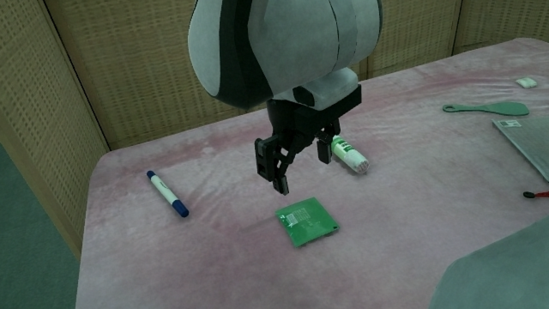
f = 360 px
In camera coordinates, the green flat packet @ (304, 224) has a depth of twenty-five inches.
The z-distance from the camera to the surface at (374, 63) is fifty-seven inches.
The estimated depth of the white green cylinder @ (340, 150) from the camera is thirty inches.
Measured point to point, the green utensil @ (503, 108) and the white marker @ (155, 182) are thirty-two inches apart.
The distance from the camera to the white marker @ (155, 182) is thirty inches.
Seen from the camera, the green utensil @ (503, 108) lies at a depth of thirty-four inches.
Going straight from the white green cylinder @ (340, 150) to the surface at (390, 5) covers thirty-three inches.
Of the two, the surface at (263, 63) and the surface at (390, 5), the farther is the surface at (390, 5).
